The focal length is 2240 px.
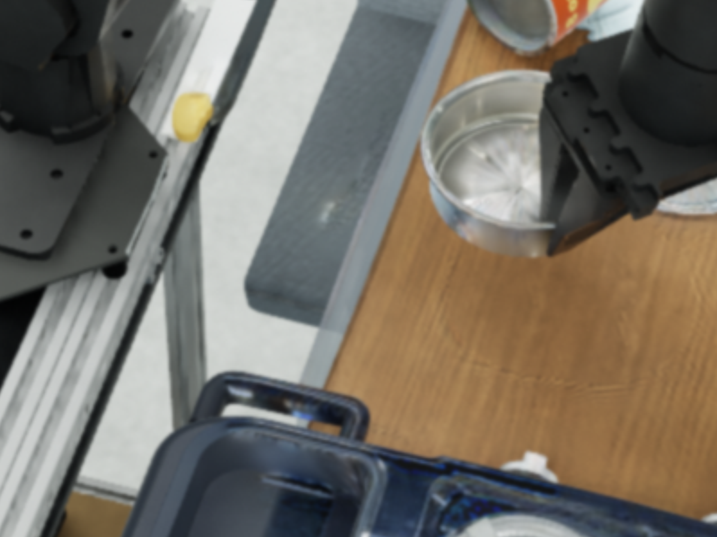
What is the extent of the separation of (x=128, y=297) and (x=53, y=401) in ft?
0.23

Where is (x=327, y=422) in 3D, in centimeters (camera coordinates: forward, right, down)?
(103.2, -1.4, 7.1)

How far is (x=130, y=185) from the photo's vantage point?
3.687ft

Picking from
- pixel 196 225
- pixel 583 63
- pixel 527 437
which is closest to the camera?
pixel 583 63

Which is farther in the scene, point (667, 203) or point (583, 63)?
point (667, 203)

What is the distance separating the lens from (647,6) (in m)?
0.90

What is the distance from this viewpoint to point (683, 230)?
3.727 ft

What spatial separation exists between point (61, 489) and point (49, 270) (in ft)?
0.35

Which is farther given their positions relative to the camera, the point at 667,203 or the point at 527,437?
the point at 667,203

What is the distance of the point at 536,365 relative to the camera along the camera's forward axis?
108.3cm

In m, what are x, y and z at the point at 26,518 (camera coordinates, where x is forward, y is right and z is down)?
(1.025, -0.152, 0.114)

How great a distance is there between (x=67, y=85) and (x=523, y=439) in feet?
0.93

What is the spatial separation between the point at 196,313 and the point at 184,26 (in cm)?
25.9

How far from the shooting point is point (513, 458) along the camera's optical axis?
1.05 m

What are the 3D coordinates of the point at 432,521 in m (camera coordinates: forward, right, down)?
(0.979, 0.032, 0.111)

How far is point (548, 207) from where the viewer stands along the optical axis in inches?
39.76

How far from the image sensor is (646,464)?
3.445 feet

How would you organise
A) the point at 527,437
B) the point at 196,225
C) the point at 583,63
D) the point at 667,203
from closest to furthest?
1. the point at 583,63
2. the point at 527,437
3. the point at 667,203
4. the point at 196,225

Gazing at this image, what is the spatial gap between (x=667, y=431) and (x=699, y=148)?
0.569 feet

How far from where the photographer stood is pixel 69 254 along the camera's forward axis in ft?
3.59

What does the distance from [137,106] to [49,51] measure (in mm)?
129

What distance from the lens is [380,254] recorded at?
1.12 metres

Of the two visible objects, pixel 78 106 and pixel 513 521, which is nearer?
pixel 513 521
